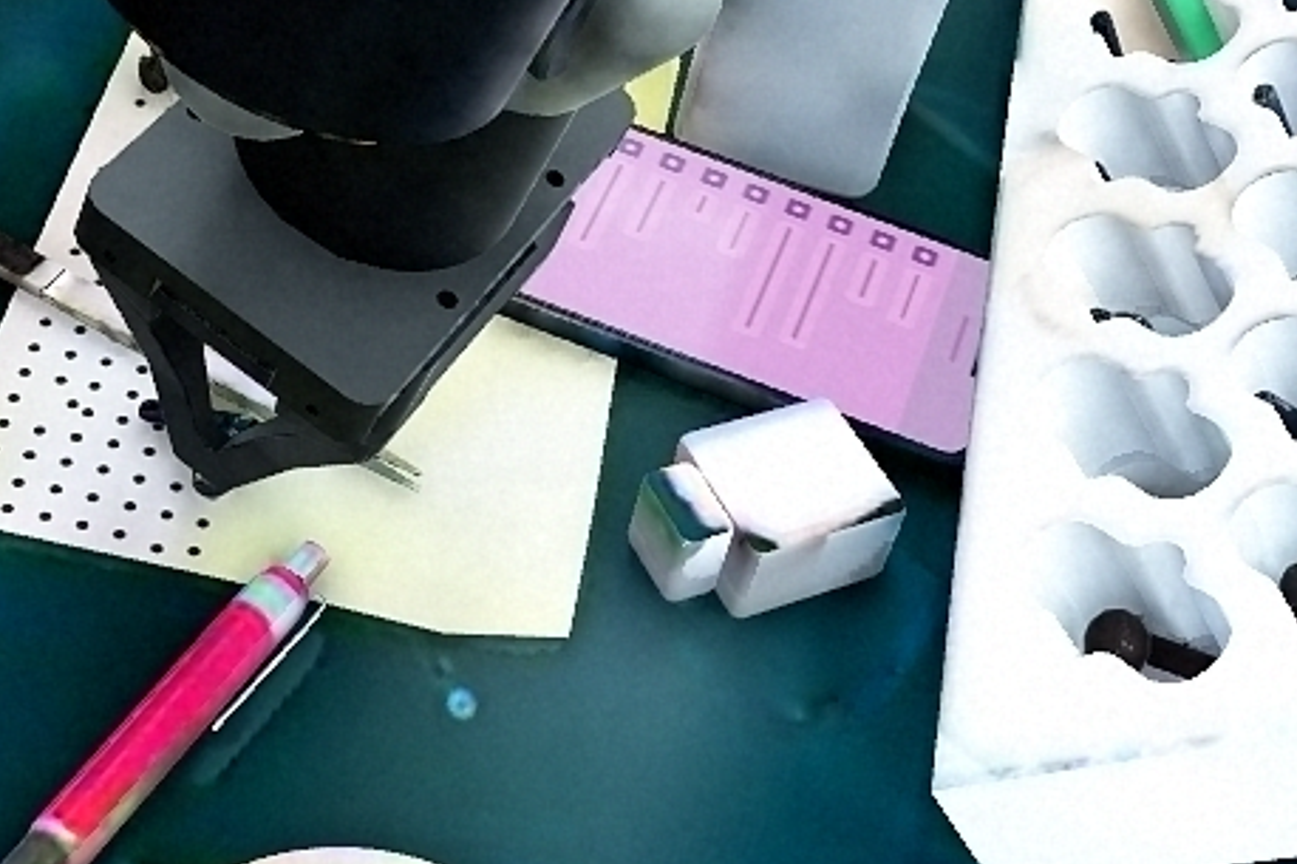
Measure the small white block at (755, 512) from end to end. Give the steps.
Real span ≈ 5.9 cm
Edge pixels: (634, 551), (881, 473)
Span in the image = sqrt((881 - 634)^2 + (551 - 473)^2) = 259 px
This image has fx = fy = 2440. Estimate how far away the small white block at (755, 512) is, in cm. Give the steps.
Distance from the camera = focal length * real span / span in the image = 2440 * 5.9 / 259 = 55.6 cm
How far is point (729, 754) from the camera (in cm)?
52.6
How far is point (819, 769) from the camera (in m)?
0.527
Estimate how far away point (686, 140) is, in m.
0.644
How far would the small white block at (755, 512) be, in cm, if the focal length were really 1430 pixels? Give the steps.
Distance from the camera = focal length * real span / span in the image = 1430 * 5.9 / 259 = 32.6 cm
